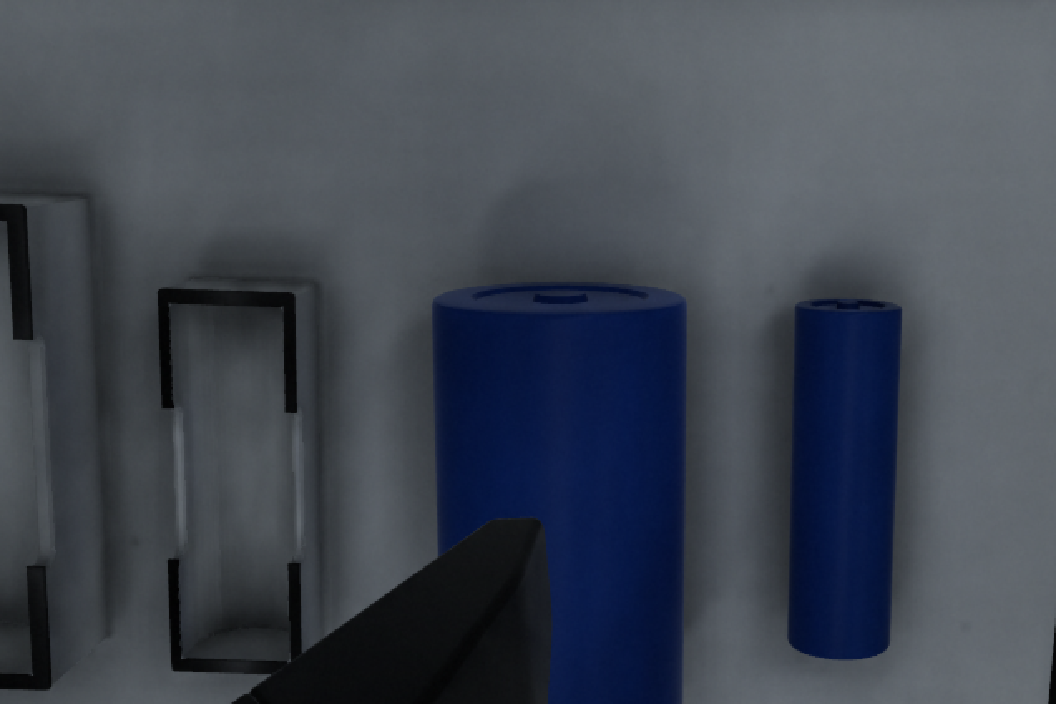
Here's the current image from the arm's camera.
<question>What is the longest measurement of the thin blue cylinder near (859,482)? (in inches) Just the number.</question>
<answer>2.0</answer>
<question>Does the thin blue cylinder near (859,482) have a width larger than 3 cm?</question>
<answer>No.</answer>
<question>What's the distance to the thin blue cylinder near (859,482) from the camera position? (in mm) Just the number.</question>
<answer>192</answer>
